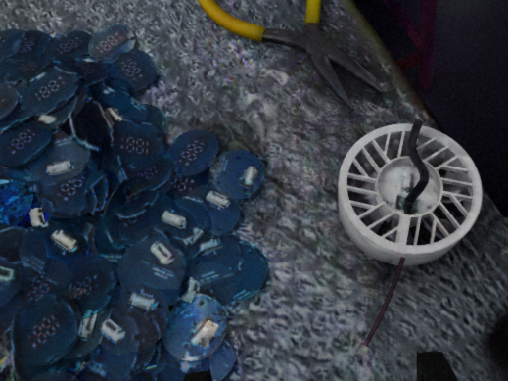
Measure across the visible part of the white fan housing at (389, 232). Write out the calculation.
True span ≈ 6.1 cm
Endpoints: (337, 189), (426, 263)
Span in pixels = √((426 - 337)² + (263 - 189)²) = 116 px
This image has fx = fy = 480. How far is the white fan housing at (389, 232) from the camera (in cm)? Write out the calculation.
Distance = focal length · true span / span in pixels = 480 · 6.1 / 116 = 25.2 cm
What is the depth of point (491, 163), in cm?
109.9
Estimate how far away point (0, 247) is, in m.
0.238
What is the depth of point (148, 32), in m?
0.340
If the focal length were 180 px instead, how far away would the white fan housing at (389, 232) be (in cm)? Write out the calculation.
Distance = focal length · true span / span in pixels = 180 · 6.1 / 116 = 9.5 cm
